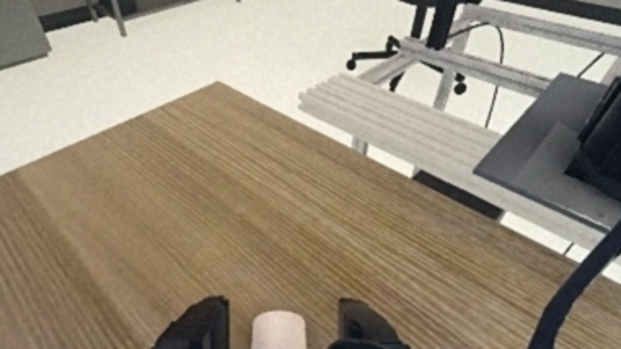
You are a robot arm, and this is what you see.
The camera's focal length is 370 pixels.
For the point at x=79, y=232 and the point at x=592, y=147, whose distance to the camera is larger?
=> the point at x=592, y=147
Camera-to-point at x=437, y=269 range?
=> 0.250 m
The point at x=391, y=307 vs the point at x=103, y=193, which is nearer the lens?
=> the point at x=391, y=307
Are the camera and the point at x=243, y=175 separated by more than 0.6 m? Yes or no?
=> no
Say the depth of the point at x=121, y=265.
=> 0.240 m
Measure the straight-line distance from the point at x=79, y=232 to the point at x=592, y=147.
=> 0.401 m
